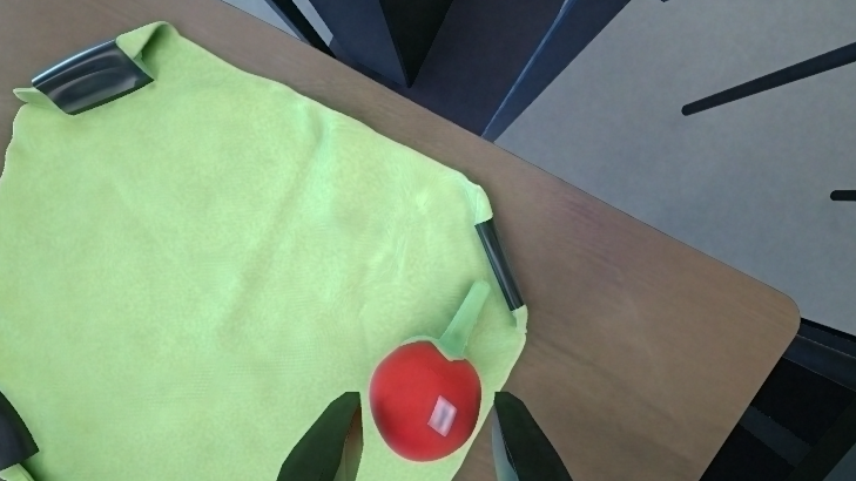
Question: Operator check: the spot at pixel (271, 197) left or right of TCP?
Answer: Left, no doubt.

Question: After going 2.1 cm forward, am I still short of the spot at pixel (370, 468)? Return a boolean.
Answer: true

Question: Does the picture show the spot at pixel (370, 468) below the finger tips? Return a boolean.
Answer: True.

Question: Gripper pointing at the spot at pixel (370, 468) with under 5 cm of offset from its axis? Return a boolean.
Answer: false

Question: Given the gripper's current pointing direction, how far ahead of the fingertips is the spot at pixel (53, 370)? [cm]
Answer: Approximately 4.6 cm.

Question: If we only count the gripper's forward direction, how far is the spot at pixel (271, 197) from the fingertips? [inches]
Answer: Roughly 1.7 in ahead of the tips.

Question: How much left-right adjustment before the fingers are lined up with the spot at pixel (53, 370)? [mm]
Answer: Roughly 222 mm left for the spot at pixel (53, 370).

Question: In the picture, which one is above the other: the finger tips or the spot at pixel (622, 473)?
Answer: The finger tips appear above the spot at pixel (622, 473) in the picture.

